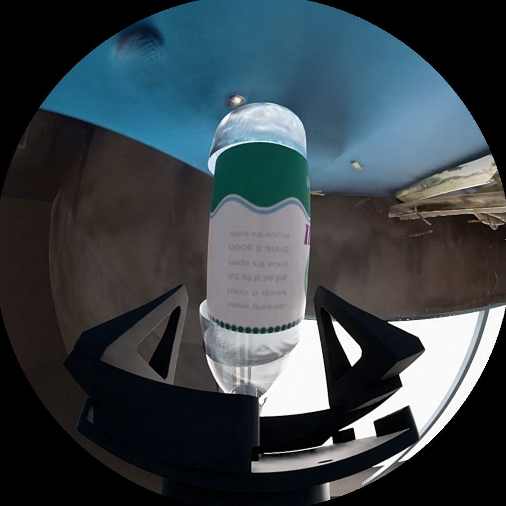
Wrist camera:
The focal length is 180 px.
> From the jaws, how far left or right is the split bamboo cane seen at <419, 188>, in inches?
7.5 inches to the right
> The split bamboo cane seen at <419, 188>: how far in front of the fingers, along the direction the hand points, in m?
approx. 0.064 metres
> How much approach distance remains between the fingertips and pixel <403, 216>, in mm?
approx. 112 millimetres
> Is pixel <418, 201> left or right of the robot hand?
right
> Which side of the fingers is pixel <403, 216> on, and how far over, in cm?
22.6 centimetres to the right
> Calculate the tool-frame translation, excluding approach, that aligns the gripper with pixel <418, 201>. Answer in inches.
8.2 inches to the right, 2.5 inches up
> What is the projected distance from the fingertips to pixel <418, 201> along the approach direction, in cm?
approx. 7.5 centimetres
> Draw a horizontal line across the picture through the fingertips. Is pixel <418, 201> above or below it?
above
